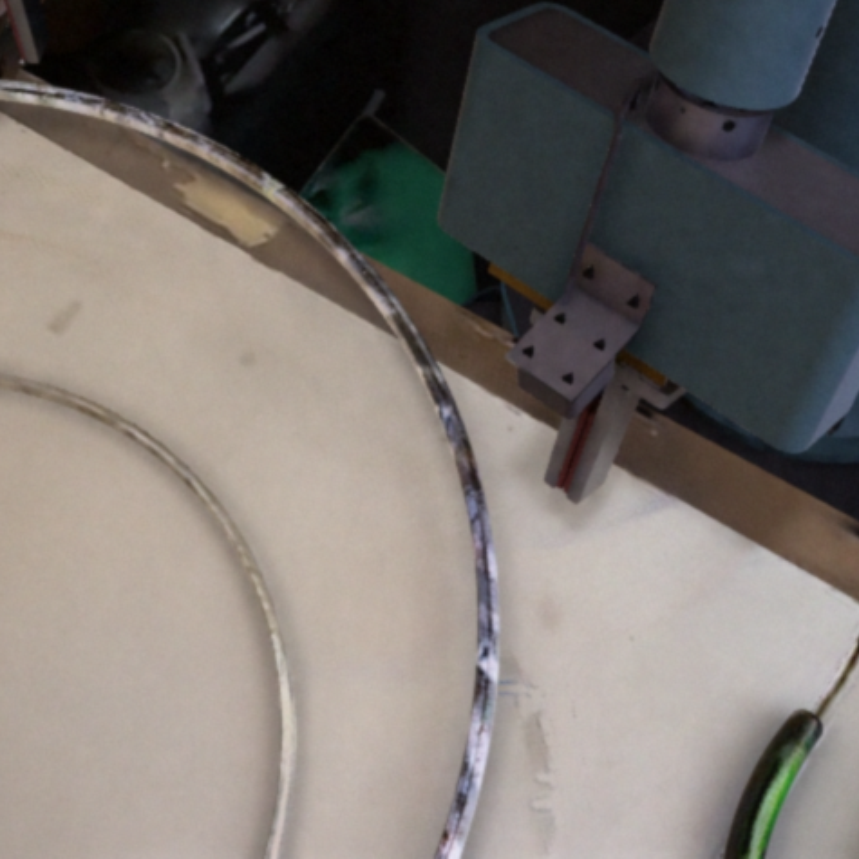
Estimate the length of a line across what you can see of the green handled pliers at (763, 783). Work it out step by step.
Actual span: about 1.5 cm
Edges: (749, 777), (788, 795)
Apparent span = sqrt((788 - 749)^2 + (795 - 777)^2) = 43 px
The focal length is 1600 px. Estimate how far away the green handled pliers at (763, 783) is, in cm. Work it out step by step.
Depth = focal length * actual span / apparent span = 1600 * 1.5 / 43 = 55.8 cm
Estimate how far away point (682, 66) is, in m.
0.46
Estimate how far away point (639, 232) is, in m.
0.50
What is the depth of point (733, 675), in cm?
59.2
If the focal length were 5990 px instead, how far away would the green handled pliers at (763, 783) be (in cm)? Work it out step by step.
Depth = focal length * actual span / apparent span = 5990 * 1.5 / 43 = 209.0 cm
